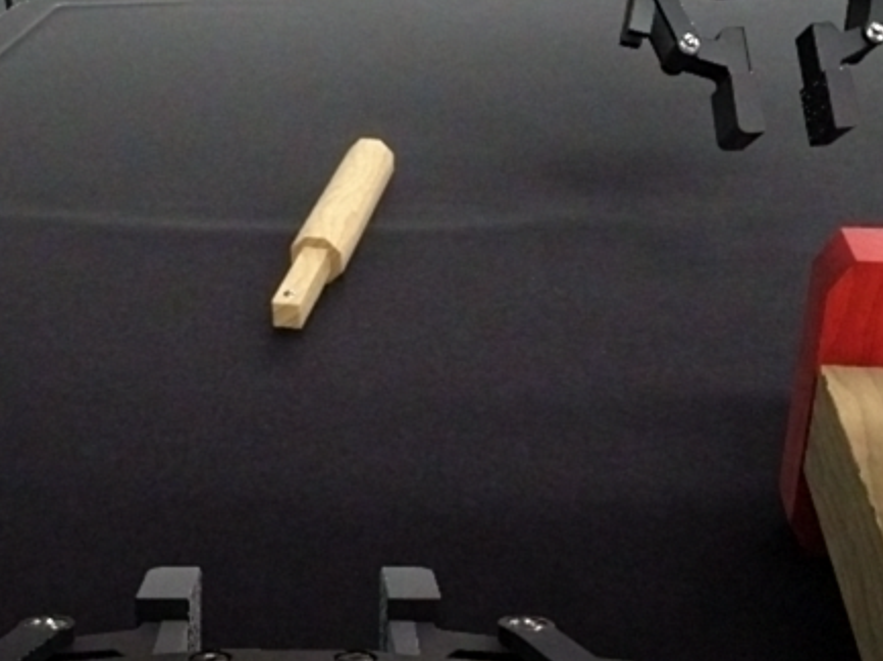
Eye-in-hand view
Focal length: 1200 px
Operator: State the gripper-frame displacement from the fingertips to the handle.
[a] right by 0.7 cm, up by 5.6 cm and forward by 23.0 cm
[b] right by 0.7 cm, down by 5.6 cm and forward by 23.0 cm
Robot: a
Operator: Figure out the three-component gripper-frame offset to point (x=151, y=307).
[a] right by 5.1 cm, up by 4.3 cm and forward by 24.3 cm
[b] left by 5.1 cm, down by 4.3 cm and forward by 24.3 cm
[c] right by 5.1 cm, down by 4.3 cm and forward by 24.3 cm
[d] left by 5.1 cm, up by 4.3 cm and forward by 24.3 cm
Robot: d
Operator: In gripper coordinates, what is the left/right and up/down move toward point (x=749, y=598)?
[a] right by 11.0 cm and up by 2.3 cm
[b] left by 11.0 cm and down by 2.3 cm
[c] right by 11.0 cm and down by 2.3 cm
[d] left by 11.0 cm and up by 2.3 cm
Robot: c
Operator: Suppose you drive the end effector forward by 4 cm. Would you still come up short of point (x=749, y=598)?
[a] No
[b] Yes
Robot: b
